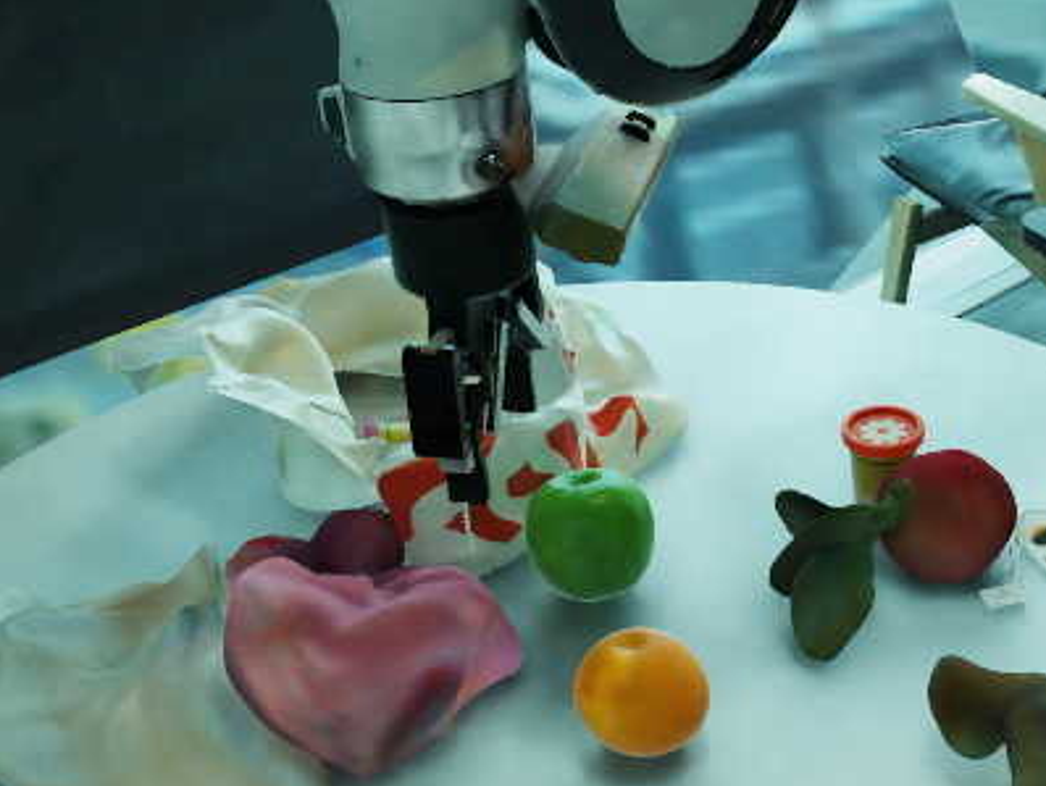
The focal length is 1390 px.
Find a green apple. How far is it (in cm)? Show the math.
Location: (587, 558)
Endpoints: (590, 467), (590, 601)
Apparent size = 601 − 467 = 134 px
Actual size ≈ 8.2 cm
Depth = focal length × actual size ÷ apparent size = 1390 × 8.2 ÷ 134 = 85.1 cm
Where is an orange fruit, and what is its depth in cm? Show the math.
Location: (618, 700)
Endpoints: (594, 644), (688, 738)
Apparent size = √((688 − 594)² + (738 − 644)²) = 133 px
Actual size ≈ 7.0 cm
Depth = focal length × actual size ÷ apparent size = 1390 × 7.0 ÷ 133 = 73.2 cm
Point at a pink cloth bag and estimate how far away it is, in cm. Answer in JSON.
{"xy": [348, 634], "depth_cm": 73.9}
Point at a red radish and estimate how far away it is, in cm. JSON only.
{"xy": [829, 584], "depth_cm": 80.4}
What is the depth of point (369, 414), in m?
1.036
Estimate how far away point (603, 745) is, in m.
0.767
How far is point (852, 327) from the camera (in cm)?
109.0
